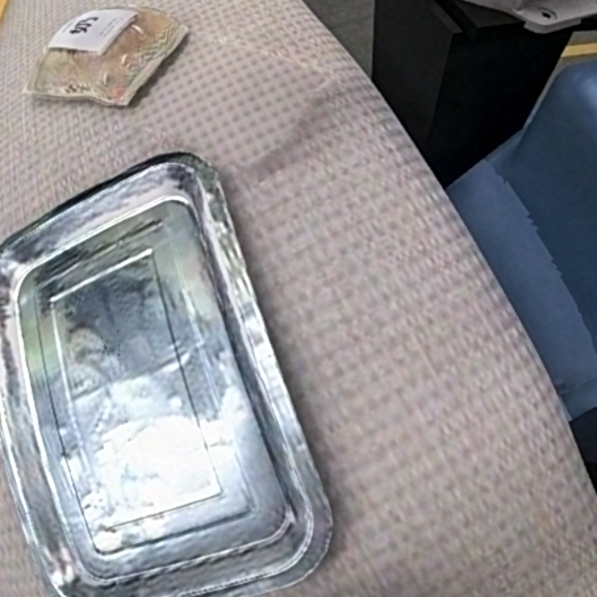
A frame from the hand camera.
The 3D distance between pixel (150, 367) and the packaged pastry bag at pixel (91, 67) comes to 8.9in.
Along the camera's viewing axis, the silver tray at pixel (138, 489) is 8.6in out.
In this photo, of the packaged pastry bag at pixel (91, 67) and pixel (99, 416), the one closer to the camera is pixel (99, 416).
